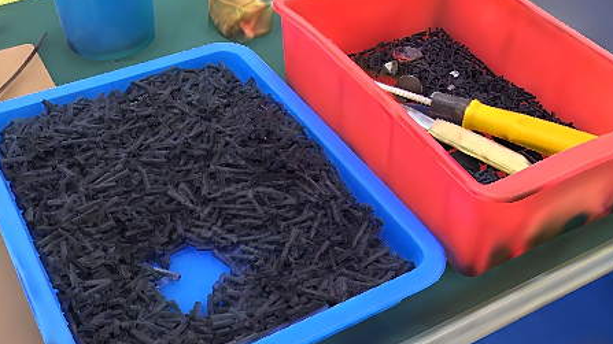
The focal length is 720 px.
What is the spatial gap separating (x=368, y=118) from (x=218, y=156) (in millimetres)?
81

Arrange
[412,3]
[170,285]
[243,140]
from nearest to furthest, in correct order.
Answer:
[170,285], [243,140], [412,3]

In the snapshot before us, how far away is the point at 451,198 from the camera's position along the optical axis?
12.96 inches

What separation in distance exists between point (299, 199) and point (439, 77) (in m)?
0.146

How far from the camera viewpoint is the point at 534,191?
306 millimetres

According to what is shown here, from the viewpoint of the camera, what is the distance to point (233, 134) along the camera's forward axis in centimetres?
38.4

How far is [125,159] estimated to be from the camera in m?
0.370

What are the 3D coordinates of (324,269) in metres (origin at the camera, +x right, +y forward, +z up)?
(0.008, 0.327, -0.044)

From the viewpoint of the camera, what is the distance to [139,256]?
334mm

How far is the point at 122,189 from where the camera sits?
1.165 ft

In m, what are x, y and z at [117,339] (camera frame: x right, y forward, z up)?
(-0.078, 0.291, -0.069)

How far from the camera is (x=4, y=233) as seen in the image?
1.053 feet

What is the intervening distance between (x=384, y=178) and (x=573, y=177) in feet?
0.310

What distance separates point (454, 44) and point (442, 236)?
16.8 centimetres

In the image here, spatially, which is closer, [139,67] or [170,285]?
[170,285]

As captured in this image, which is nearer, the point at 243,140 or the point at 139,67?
the point at 243,140

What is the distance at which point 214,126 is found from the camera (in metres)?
0.387
